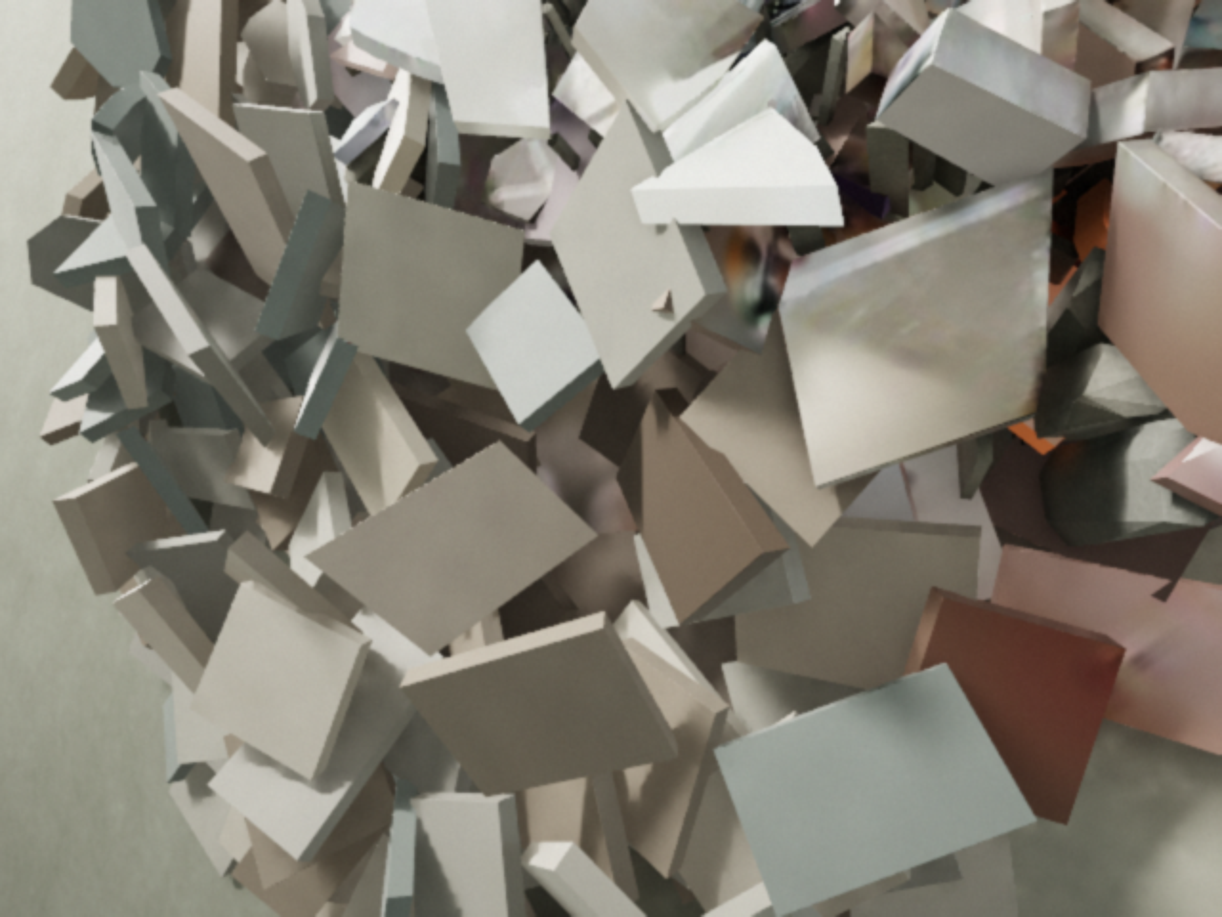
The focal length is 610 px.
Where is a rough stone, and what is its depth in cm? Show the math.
Pixel: (1114, 503)
Opposite edges: (1111, 433), (1137, 536)
Size in the image = sqrt((1137 - 1111)^2 + (536 - 433)^2) = 106 px
True size ≈ 5.8 cm
Distance from the camera = focal length * true size / size in the image = 610 * 5.8 / 106 = 33.4 cm
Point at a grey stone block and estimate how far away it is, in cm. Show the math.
Pixel: (955, 100)
Opposite edges: (901, 58), (1071, 148)
Size in the image = sqrt((1071 - 901)^2 + (148 - 58)^2) = 192 px
True size ≈ 10.1 cm
Distance from the camera = focal length * true size / size in the image = 610 * 10.1 / 192 = 32.1 cm
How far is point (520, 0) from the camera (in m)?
0.422
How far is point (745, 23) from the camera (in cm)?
36.0
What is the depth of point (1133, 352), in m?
0.309
